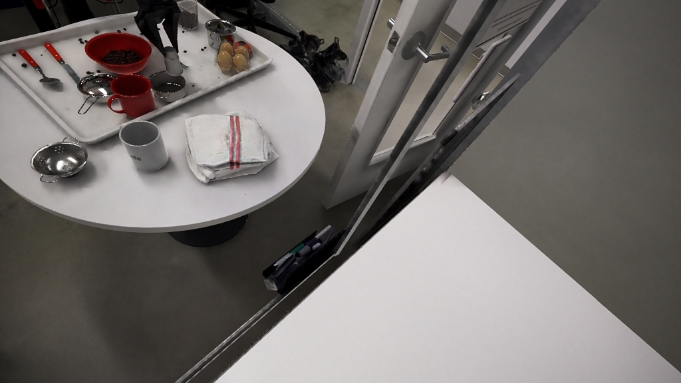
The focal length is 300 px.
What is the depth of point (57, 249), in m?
1.231
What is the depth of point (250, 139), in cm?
78.8
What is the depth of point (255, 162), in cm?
78.3
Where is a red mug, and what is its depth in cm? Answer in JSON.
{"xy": [134, 102], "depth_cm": 77.1}
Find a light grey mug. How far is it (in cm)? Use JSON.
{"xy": [146, 133], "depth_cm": 73.8}
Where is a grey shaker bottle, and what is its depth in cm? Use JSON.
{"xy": [173, 60], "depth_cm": 81.8}
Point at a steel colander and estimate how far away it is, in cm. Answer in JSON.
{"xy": [58, 161], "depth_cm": 69.1}
